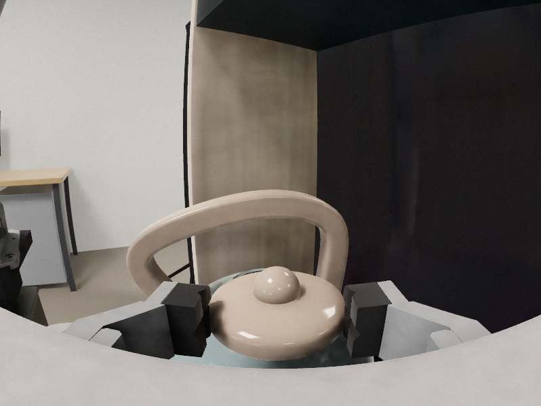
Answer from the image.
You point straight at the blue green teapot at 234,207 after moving 20 mm left and 23 mm up.
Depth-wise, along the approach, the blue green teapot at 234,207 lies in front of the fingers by 46 mm.
